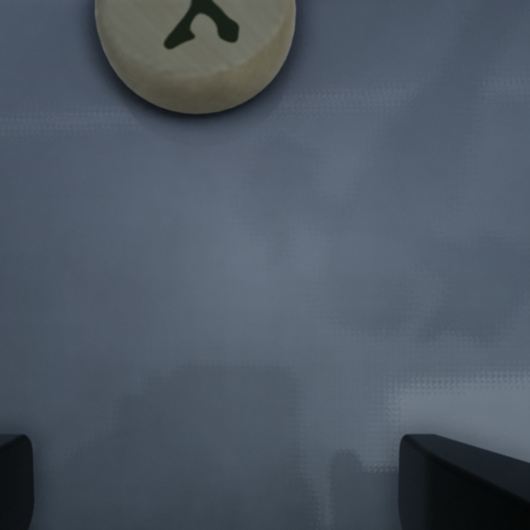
Moving straight along its axis, the tool tip reaches the level of the point at column 186, row 87 after 41mm.
For pointing at the point at column 215, row 16, the required shift in the wrist image is up.
The left-right offset of the point at column 215, row 16 with respect to the end effector is 2mm left.
To line the gripper up with the point at column 186, row 87, it should move 7mm left and 53mm up.
